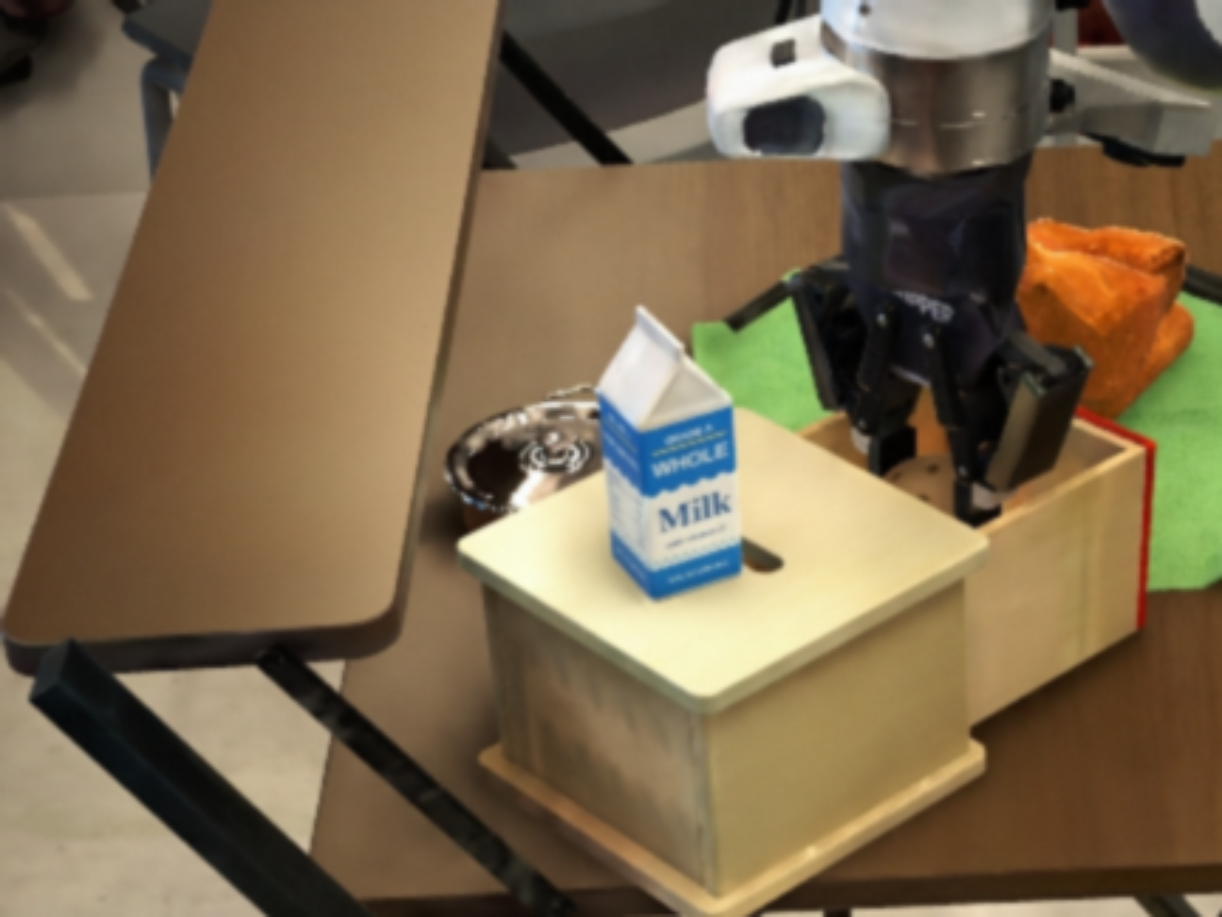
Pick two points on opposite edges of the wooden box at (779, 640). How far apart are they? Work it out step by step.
Real span ≈ 22.7 cm
Opposite edges: (489, 786), (987, 537)
Apparent span = √((987 - 489)² + (786 - 537)²) = 557 px
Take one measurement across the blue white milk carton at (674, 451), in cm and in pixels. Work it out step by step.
Real span ≈ 5.2 cm
Opposite edges: (602, 458), (735, 447)
Apparent span = √((735 - 602)² + (458 - 447)²) = 133 px
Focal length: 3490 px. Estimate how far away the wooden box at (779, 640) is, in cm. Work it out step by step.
Distance = focal length × real span / apparent span = 3490 × 22.7 / 557 = 142.2 cm
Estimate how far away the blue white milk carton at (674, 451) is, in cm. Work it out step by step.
Distance = focal length × real span / apparent span = 3490 × 5.2 / 133 = 136.5 cm
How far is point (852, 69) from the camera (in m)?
1.302
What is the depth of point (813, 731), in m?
1.325
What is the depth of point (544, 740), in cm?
137.6
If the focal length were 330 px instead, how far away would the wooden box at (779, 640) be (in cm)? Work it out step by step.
Distance = focal length × real span / apparent span = 330 × 22.7 / 557 = 13.4 cm
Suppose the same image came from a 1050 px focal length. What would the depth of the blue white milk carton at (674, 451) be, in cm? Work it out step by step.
Distance = focal length × real span / apparent span = 1050 × 5.2 / 133 = 41.1 cm
